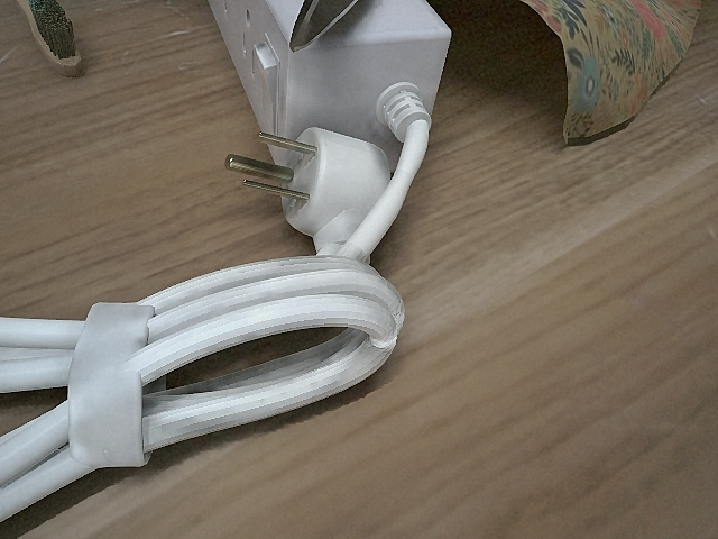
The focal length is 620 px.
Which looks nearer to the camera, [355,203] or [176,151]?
[355,203]

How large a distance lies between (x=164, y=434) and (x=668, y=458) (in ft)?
0.391

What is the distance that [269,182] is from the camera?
0.652ft

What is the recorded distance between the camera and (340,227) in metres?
0.163

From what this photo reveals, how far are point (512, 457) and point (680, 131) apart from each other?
172 mm

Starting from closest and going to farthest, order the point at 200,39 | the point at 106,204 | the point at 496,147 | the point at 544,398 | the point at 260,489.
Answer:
the point at 260,489 → the point at 544,398 → the point at 106,204 → the point at 496,147 → the point at 200,39

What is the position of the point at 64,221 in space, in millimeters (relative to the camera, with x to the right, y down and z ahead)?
(-85, -14, 177)

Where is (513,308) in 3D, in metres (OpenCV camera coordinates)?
(0.044, 0.011, 0.177)

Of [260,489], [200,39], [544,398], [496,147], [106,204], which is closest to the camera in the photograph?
[260,489]

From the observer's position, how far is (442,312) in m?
0.172

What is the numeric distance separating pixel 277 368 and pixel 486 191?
103 millimetres

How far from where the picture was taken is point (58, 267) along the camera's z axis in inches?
6.54

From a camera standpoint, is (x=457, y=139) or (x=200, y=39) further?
(x=200, y=39)

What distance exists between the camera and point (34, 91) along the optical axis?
214mm

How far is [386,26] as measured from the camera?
0.170 metres

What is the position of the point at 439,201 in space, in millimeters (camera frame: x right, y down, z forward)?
(26, -22, 203)

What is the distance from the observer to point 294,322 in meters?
0.122

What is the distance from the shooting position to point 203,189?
0.193 meters

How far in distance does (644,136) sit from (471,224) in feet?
0.320

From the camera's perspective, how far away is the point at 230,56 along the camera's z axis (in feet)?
0.801

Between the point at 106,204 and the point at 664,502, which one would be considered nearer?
the point at 664,502

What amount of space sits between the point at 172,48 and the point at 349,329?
0.155 m

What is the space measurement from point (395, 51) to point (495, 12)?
15.3 cm
